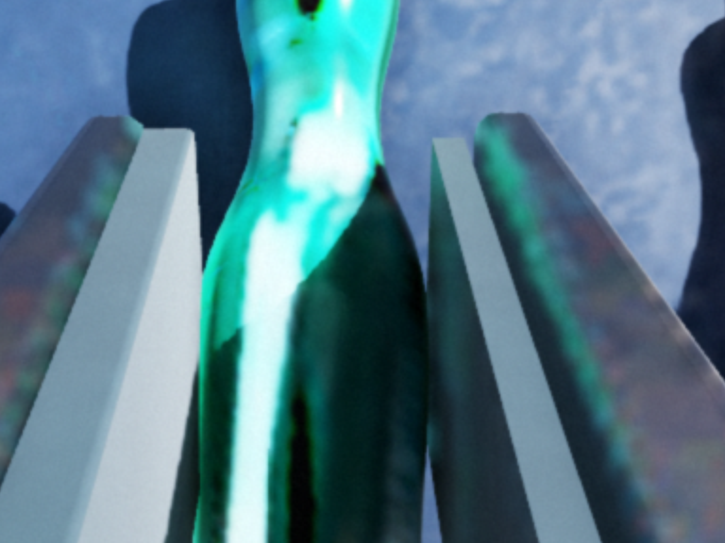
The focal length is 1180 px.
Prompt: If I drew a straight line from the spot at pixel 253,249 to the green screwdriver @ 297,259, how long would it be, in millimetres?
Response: Approximately 3 mm.

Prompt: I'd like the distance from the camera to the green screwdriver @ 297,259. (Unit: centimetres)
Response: Approximately 7.2 cm.

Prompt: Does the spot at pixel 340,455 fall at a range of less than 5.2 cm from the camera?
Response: No.

